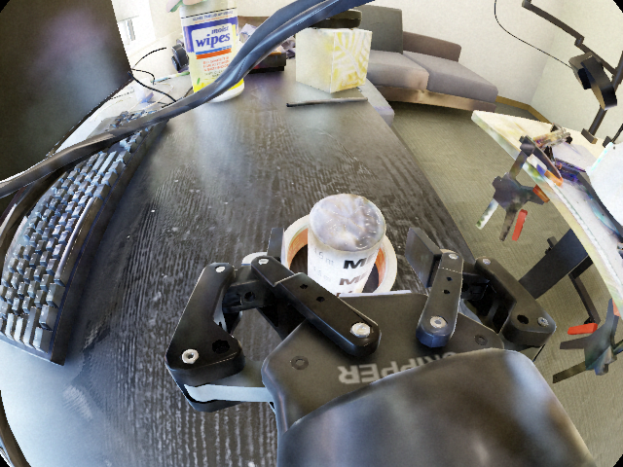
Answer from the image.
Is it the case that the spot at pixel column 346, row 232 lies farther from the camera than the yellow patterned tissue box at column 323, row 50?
nope
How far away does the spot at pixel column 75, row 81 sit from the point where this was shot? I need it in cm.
roughly 22.3 centimeters
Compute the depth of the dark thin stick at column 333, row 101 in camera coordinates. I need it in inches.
roughly 17.4 inches
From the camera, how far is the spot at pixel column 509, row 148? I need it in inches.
roughly 15.5 inches
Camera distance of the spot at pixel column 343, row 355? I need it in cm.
roughly 7.0 centimeters
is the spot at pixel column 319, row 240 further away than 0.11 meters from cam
yep
